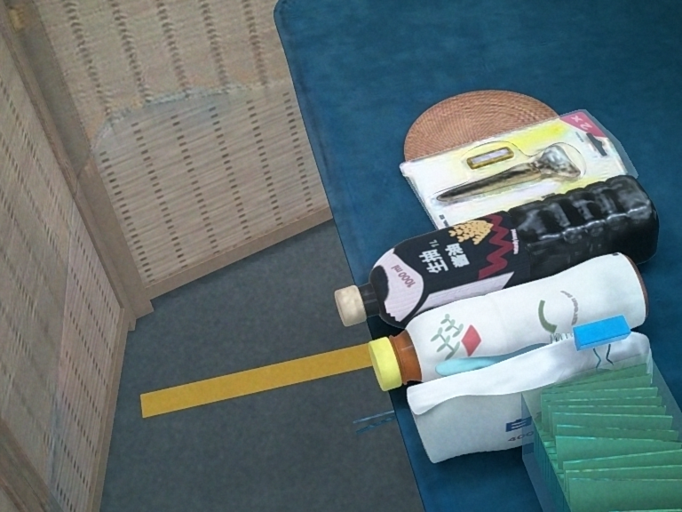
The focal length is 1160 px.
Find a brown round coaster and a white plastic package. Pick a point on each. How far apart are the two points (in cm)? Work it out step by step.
Brown round coaster: pixel (463, 125), depth: about 114.0 cm
White plastic package: pixel (464, 429), depth: about 86.5 cm
Gap in the image plane: about 26.0 cm
Depth gap = 114.0 - 86.5 = 27.5 cm
Distance = sqrt(gap in the image plane^2 + depth gap^2) = sqrt(26.0^2 + 27.5^2) = 37.8 cm
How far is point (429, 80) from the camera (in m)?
1.20
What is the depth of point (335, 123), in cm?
117.3
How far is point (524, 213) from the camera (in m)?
0.97
